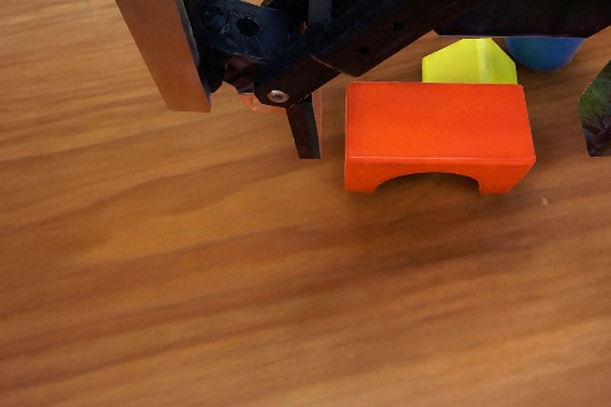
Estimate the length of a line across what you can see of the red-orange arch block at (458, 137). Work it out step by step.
Actual size ≈ 6.0 cm
Edges: (345, 136), (531, 138)
Size in pixels = √((531 - 345)² + (138 - 136)²) = 186 px
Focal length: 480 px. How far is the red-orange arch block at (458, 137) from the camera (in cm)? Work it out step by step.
Depth = focal length × actual size / size in pixels = 480 × 6.0 / 186 = 15.5 cm
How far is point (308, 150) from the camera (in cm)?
14.6
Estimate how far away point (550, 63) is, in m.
0.19
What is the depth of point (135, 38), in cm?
8.6
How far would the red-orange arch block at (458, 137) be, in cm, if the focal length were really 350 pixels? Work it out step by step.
Depth = focal length × actual size / size in pixels = 350 × 6.0 / 186 = 11.3 cm
